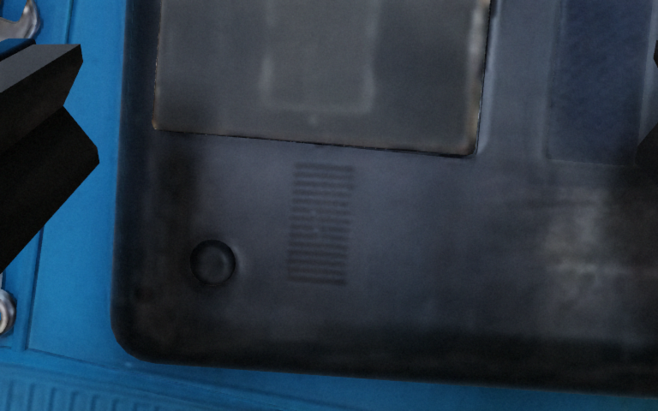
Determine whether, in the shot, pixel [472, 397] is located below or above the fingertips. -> Below
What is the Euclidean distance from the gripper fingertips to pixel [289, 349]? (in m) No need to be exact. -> 0.08 meters
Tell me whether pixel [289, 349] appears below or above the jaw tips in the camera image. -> Below
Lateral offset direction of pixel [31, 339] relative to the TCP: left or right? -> Left
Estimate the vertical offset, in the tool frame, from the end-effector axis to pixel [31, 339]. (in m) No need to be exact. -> Down 0.09 meters
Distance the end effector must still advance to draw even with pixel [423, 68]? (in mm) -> 45 millimeters
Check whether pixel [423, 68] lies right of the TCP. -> Yes
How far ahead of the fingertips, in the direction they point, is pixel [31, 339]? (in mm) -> 48 millimeters
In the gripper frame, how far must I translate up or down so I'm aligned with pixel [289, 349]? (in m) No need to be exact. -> Down 0.08 meters
